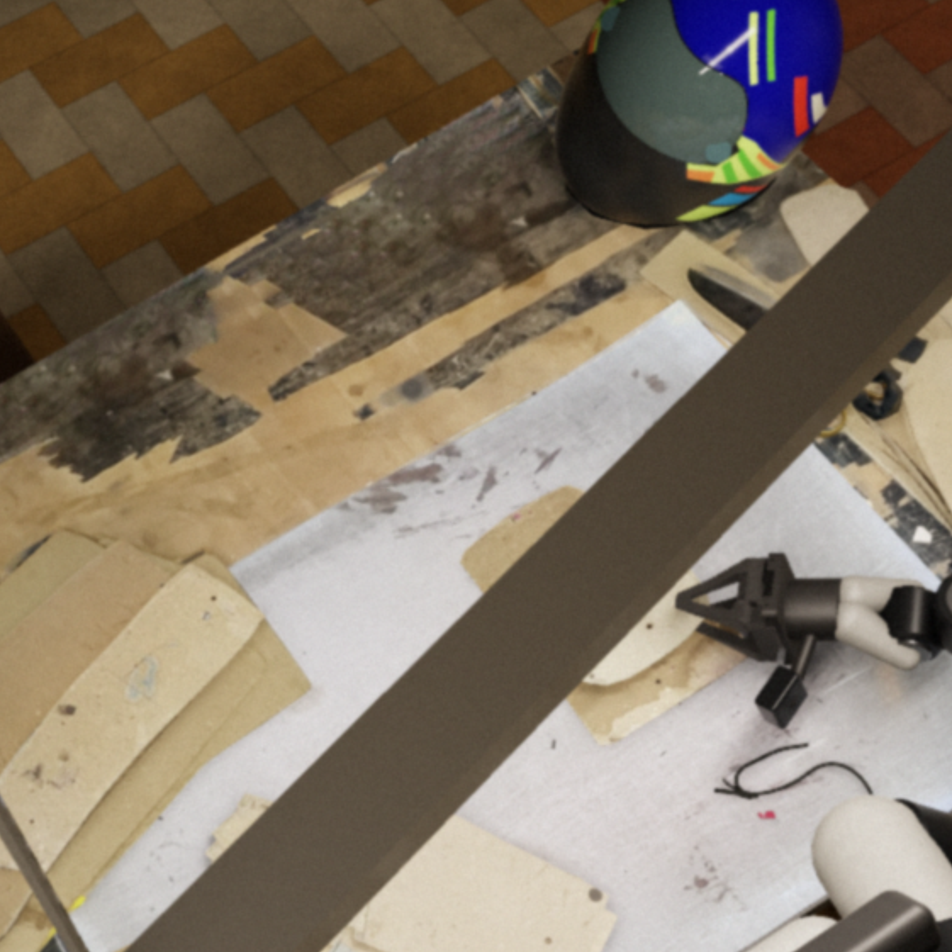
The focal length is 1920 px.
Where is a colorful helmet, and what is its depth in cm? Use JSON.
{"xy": [766, 29], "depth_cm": 181.3}
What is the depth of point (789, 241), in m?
2.02
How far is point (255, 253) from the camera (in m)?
2.06
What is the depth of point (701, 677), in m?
1.79
